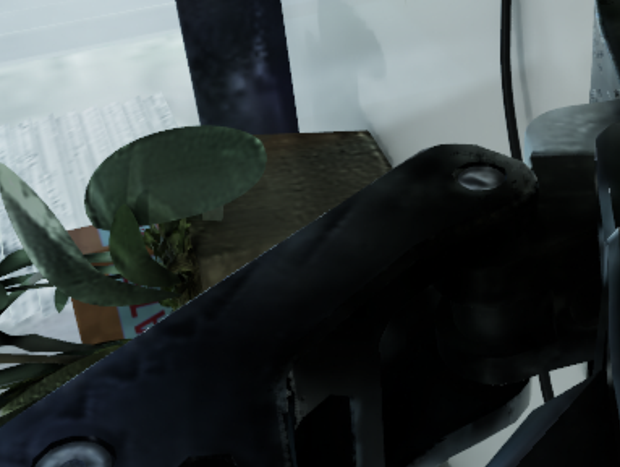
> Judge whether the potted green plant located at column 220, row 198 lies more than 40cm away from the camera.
yep
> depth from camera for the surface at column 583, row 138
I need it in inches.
about 5.3in
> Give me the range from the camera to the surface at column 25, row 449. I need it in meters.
about 0.092m
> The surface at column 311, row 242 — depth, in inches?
about 4.4in
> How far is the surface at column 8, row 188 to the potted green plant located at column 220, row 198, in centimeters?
about 11.1cm
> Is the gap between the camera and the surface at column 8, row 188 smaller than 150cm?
yep
